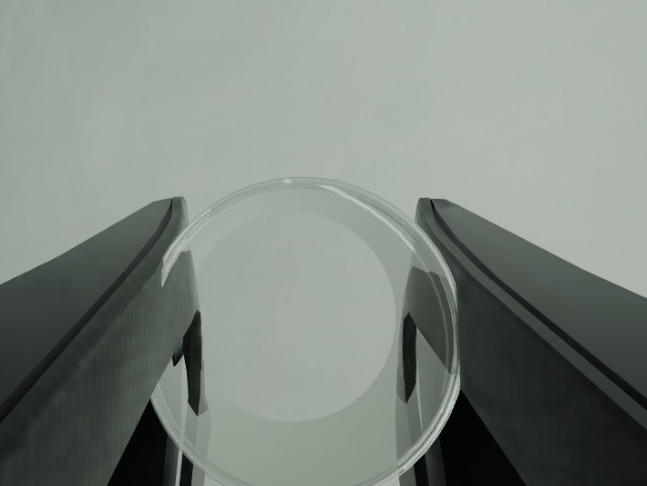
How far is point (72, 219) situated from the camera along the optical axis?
8.39 inches

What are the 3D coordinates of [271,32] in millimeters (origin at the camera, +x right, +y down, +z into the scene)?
(-13, -51, 218)

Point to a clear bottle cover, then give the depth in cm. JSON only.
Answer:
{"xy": [334, 391], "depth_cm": 6.5}

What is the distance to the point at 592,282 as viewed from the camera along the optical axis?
0.061m

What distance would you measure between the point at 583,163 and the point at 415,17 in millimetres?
53

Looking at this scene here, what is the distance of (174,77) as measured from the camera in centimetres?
21.6

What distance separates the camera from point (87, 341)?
4.6 centimetres

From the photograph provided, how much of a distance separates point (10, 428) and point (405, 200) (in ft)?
0.612

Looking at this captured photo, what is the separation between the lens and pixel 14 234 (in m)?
0.212

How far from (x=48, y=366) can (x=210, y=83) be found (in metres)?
0.179

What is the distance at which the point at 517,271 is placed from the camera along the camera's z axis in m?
0.064

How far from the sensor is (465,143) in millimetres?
220

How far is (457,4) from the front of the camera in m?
0.221

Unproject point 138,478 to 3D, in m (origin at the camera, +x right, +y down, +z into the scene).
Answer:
(-0.015, 0.020, 0.077)

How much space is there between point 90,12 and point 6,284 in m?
0.173
